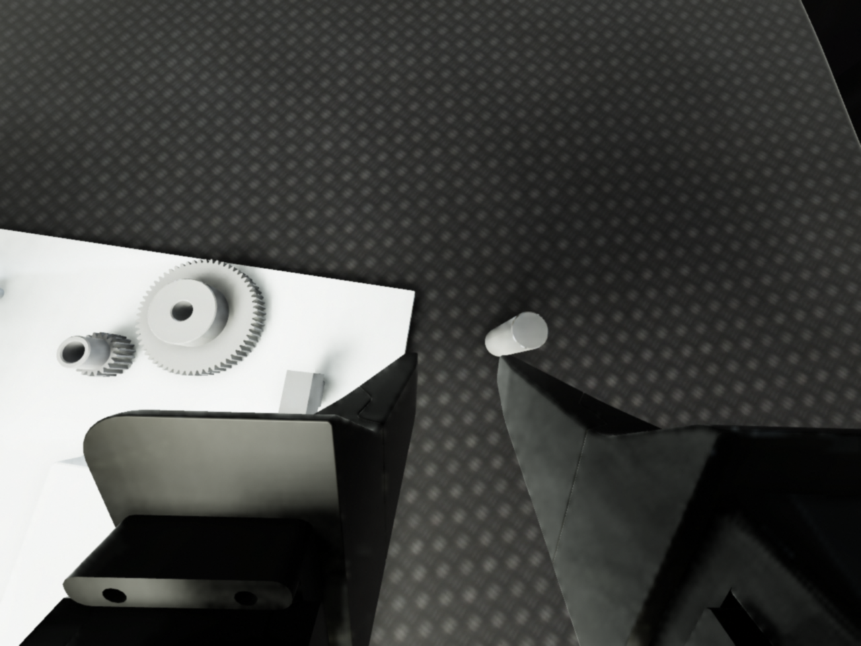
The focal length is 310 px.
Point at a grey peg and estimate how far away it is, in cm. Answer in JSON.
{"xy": [501, 339], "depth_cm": 14.8}
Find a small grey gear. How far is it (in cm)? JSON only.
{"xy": [92, 350], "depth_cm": 15.1}
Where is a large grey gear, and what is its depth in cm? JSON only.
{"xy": [198, 340], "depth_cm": 15.5}
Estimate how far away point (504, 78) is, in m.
0.218
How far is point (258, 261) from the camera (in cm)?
18.8
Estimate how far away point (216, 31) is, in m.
0.221
